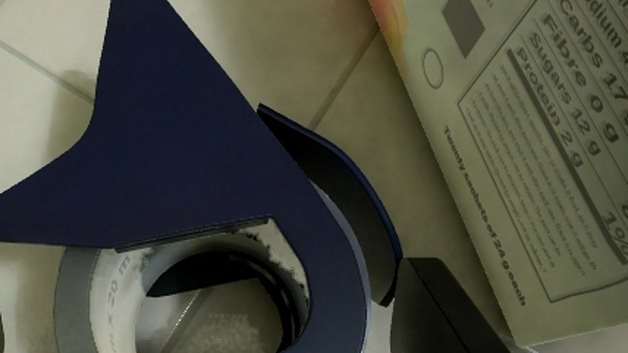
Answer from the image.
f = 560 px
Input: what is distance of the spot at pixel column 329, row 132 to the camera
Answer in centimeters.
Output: 16.5cm
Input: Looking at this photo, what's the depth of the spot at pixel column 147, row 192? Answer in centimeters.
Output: 9.0cm
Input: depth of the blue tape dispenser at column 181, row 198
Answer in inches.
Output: 3.6in
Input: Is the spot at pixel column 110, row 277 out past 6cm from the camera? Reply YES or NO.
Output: YES
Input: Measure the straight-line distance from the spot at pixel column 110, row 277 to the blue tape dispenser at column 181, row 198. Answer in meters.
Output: 0.024m
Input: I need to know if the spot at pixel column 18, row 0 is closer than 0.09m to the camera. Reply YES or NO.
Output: NO
